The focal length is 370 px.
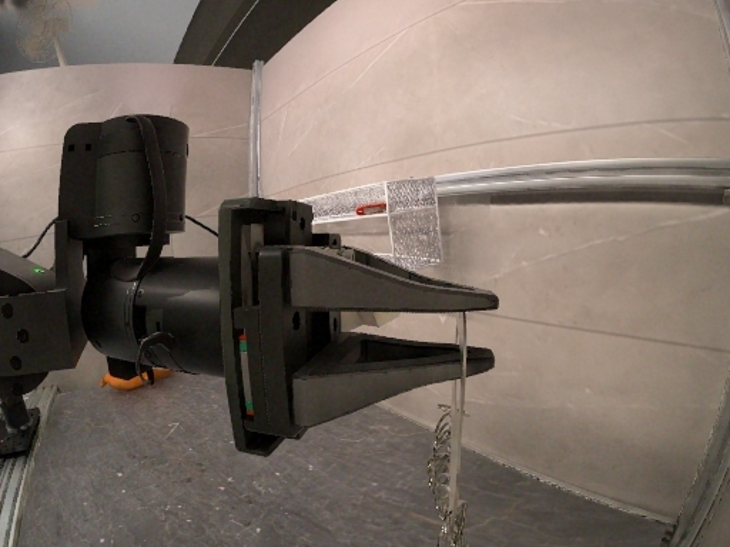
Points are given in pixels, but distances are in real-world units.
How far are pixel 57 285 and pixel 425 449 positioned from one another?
0.549 meters

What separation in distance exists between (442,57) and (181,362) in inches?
22.85

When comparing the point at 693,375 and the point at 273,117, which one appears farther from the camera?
the point at 273,117

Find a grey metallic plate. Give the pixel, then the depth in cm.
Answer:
(451,514), 9.4 cm

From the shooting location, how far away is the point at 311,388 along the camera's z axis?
0.123 m

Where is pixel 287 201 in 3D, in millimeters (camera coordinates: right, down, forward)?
(-31, -28, 140)

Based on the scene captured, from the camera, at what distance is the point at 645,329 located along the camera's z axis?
13.17 inches

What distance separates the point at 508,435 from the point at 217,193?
3.393 ft

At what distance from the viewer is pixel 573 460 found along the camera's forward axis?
41.3 cm

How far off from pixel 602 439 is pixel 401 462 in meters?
0.299

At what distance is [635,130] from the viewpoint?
316 mm

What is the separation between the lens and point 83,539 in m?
0.296

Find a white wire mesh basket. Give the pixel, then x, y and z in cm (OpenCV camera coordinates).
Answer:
(432, 262), at (10.2, -1.6, 54.8)

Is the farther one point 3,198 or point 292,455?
point 3,198

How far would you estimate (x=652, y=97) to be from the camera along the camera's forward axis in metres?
0.290

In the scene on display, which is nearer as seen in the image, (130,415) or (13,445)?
(13,445)

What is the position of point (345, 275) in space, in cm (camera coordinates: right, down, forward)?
(-0.6, 0.1, 12.1)

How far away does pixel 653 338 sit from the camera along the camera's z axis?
32.6 centimetres

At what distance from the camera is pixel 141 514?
370 millimetres
